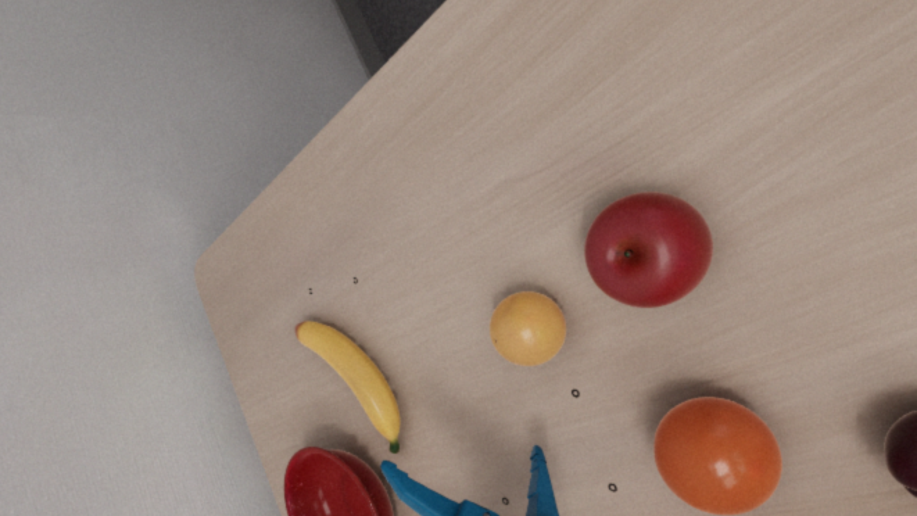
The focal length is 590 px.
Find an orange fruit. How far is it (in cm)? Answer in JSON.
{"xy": [705, 454], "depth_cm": 35.3}
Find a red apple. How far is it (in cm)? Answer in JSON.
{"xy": [631, 267], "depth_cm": 36.6}
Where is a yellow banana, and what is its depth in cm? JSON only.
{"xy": [329, 350], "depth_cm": 63.7}
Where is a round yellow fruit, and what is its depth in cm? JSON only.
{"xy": [534, 330], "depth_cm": 44.0}
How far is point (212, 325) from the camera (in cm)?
87.1
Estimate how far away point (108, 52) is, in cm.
101.7
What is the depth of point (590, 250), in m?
0.383
